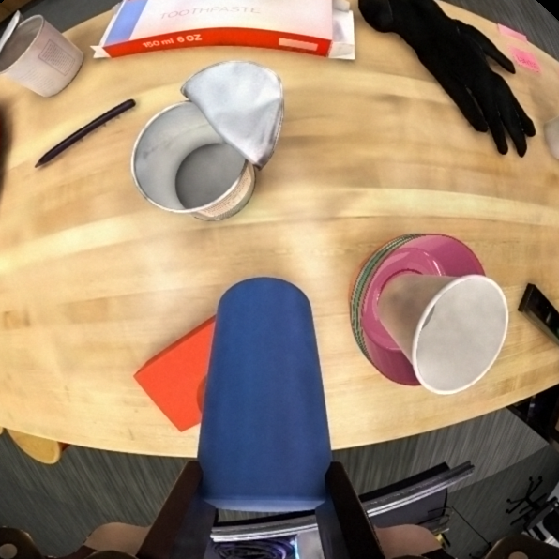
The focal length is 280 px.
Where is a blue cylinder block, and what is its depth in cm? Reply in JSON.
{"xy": [263, 413], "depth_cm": 6.6}
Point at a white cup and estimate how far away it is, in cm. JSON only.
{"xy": [444, 337], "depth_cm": 20.1}
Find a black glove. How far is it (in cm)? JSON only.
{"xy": [447, 63], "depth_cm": 17.9}
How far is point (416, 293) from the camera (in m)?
0.165
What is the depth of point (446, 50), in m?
0.169
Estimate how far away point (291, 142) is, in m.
0.223
